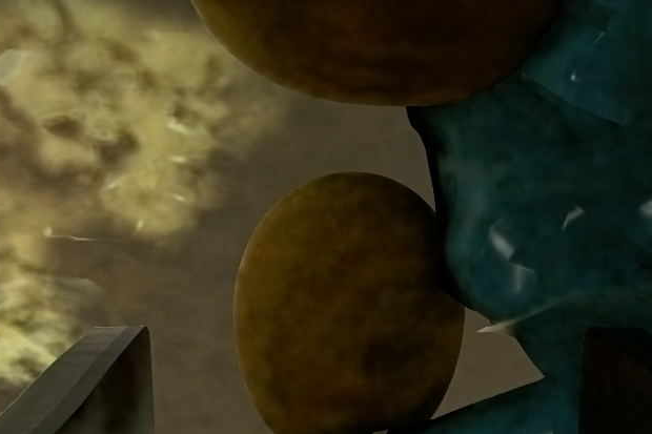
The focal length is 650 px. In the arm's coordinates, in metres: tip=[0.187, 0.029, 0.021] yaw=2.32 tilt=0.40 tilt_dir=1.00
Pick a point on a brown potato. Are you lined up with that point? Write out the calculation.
Brown potato: at (333, 333)
Where the gripper would land: (351, 324)
Gap right in the picture: about -0.003 m
Gap up in the picture: about -0.002 m
Picture right, in the arm's axes = (cos(yaw), sin(yaw)) = (cos(2.32), sin(2.32)) = (-0.681, 0.732)
Picture up, in the arm's axes = (-sin(yaw), cos(yaw)) = (-0.732, -0.681)
Move = gap right * picture right + gap up * picture up = -0.003 * (-0.681, 0.732) + (-0.002) * (-0.732, -0.681) = (0.004, -0.001) m
Goal = tip + move = (0.187, 0.029) + (0.004, -0.001) = (0.191, 0.028) m
Length of the move = sqrt(0.004^2 + (-0.001)^2) = 0.004 m
Lined up (within 0.02 m)? 0.004 < 0.02, so yes
